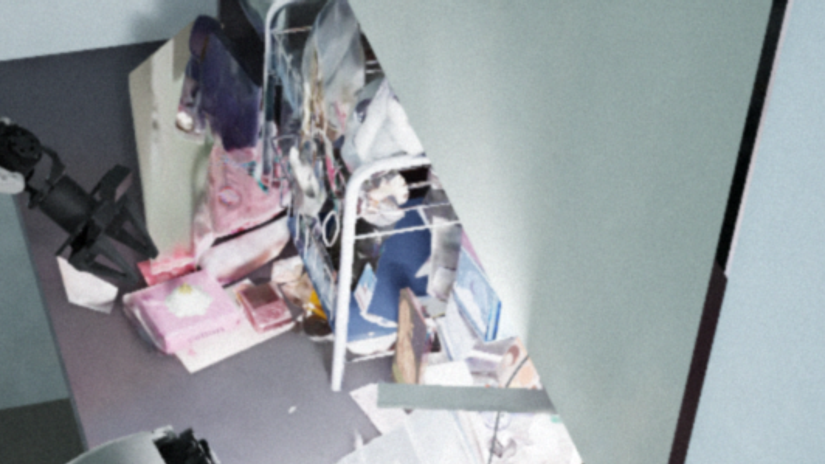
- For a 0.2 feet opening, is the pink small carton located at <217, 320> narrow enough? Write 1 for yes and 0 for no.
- 0
